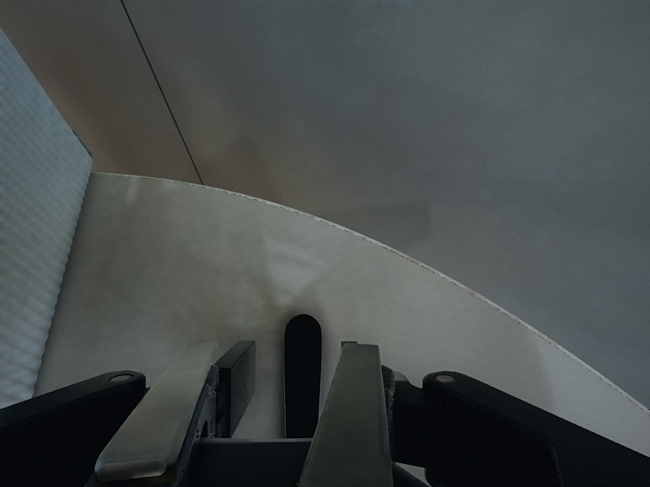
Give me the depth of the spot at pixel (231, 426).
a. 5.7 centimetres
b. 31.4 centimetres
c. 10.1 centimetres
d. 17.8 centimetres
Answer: c. 10.1 centimetres
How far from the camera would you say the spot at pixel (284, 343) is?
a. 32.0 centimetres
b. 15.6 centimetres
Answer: b. 15.6 centimetres
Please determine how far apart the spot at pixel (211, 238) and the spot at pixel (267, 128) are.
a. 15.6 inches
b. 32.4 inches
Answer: a. 15.6 inches
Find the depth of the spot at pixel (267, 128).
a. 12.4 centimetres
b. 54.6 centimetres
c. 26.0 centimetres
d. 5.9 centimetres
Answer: b. 54.6 centimetres
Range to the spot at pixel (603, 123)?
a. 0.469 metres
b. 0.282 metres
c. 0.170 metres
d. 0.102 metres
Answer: b. 0.282 metres
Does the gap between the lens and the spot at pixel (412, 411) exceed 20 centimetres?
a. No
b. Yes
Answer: a. No
